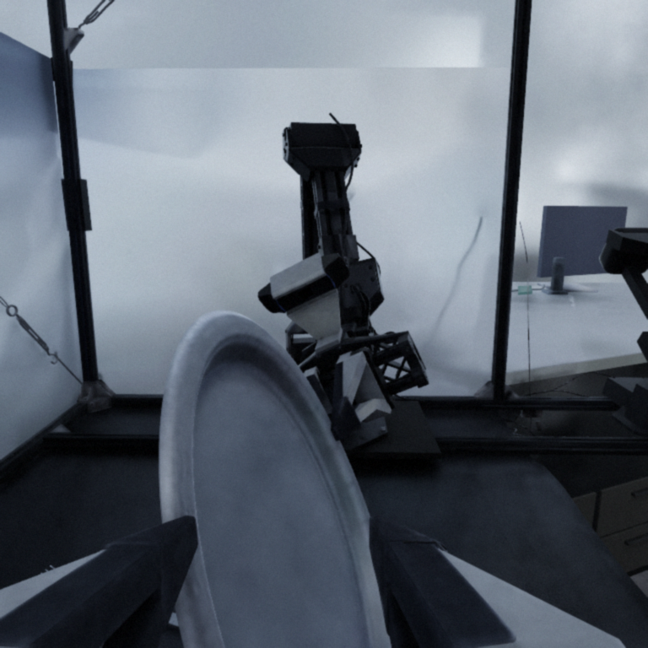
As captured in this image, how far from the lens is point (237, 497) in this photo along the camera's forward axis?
0.242 m

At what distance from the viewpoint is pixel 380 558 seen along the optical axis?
0.130 metres

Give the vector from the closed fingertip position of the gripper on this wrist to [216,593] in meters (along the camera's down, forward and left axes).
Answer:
(0.045, 0.047, 0.029)

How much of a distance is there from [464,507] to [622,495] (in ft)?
3.632

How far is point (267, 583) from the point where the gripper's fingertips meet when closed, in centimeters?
10.8

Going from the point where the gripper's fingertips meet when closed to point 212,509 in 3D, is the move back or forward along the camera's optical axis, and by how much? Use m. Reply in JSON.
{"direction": "forward", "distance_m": 0.069}

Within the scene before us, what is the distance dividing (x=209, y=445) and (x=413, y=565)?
0.149 m

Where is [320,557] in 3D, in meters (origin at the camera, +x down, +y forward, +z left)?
(0.141, 0.309, 0.002)

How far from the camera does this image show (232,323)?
27.4 centimetres

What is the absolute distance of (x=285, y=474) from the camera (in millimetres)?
310

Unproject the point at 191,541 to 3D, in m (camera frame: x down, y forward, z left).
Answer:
(0.061, 0.144, 0.037)

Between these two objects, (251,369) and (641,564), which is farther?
(641,564)

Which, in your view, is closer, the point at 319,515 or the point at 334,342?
the point at 319,515

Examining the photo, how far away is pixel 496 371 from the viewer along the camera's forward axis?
3.031 ft

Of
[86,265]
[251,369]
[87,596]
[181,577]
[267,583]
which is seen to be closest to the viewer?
[87,596]

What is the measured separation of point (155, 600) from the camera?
0.122 meters

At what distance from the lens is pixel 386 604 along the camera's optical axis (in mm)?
124

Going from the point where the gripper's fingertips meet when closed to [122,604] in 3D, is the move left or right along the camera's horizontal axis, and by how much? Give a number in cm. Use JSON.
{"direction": "left", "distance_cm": 2.8}

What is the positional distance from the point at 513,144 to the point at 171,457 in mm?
823

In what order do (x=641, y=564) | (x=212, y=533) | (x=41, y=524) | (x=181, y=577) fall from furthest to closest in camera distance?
1. (x=641, y=564)
2. (x=41, y=524)
3. (x=212, y=533)
4. (x=181, y=577)

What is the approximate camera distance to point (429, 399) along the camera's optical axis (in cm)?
93.8

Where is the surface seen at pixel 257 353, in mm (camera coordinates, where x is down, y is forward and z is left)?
(18, 313, 40)

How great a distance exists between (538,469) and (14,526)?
26.58 inches

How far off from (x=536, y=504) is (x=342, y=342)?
0.362 metres

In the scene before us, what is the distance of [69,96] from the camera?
32.62 inches

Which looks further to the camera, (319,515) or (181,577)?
(319,515)

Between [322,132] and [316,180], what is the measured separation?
3.08 inches
